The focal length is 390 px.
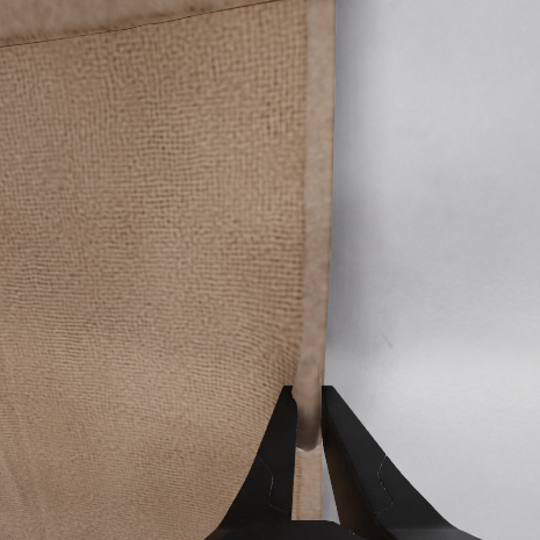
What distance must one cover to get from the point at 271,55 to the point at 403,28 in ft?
0.15

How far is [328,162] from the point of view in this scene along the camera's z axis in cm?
13.5

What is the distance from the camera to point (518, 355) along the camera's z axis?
0.16 metres

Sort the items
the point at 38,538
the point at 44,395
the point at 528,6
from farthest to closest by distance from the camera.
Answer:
1. the point at 38,538
2. the point at 44,395
3. the point at 528,6

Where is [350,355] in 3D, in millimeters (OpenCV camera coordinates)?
(35, 38, 174)

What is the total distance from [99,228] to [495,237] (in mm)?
155

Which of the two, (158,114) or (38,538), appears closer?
(158,114)

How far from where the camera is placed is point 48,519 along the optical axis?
227mm

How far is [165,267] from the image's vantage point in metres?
0.16

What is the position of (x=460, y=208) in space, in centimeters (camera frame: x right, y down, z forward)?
(7.0, -2.3, 15.0)

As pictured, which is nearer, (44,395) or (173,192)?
(173,192)

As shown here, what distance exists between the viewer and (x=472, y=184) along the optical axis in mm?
147

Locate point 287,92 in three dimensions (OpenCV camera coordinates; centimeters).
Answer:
(0.5, -5.9, 13.4)

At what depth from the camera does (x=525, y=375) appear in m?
0.16

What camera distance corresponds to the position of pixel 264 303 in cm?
15.0

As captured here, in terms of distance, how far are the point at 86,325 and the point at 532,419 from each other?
0.20 m

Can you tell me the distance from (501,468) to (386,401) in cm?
5.9

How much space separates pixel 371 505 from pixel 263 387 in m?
0.07

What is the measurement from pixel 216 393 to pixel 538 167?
150 millimetres

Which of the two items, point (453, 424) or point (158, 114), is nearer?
point (158, 114)

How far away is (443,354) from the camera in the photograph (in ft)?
0.55

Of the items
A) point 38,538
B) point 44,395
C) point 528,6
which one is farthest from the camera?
point 38,538

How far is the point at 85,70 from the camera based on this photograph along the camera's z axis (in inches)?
5.81
